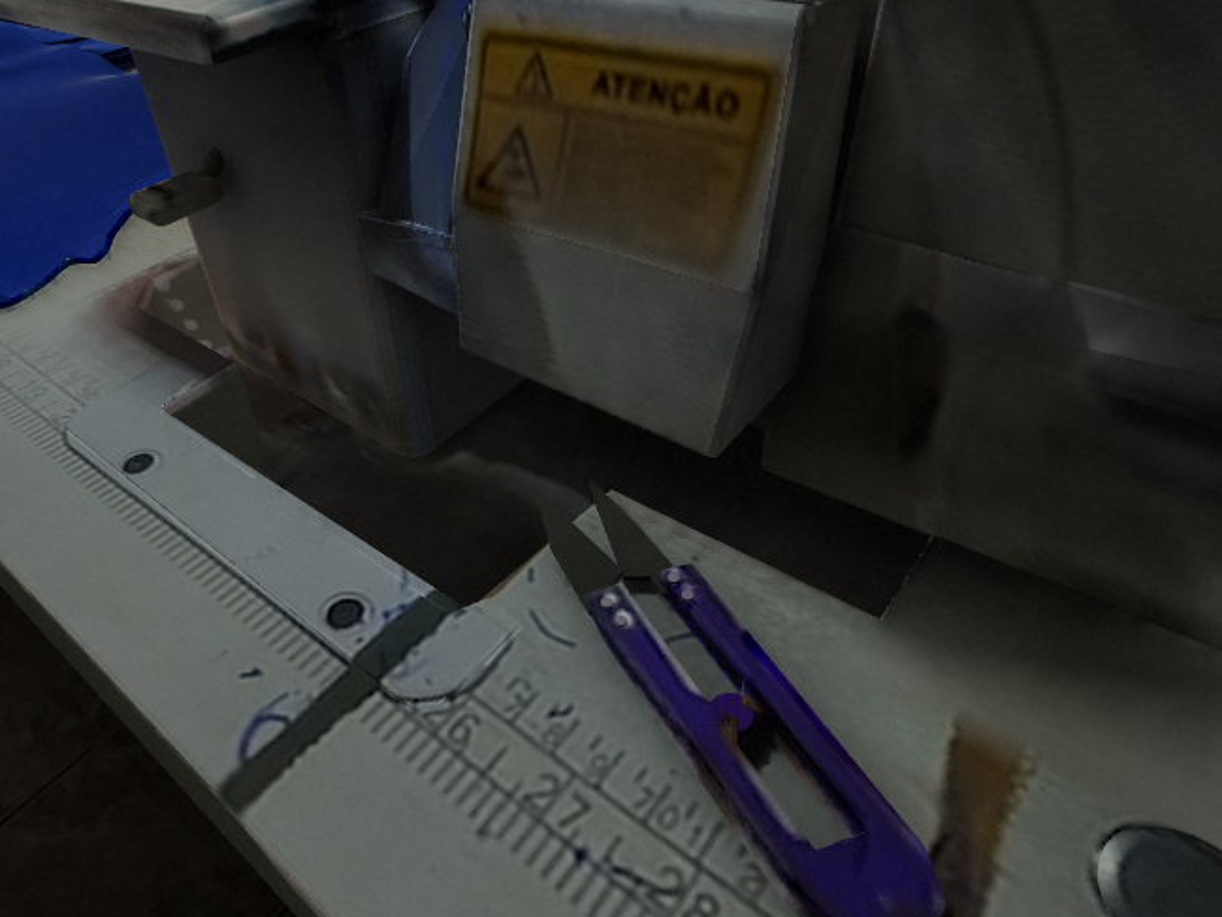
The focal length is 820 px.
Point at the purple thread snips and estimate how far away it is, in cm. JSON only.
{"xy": [831, 887], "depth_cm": 12.3}
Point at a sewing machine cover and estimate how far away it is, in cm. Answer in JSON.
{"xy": [690, 159], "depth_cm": 14.8}
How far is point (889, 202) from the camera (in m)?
0.162
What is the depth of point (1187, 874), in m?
0.128
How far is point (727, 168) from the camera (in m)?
0.144
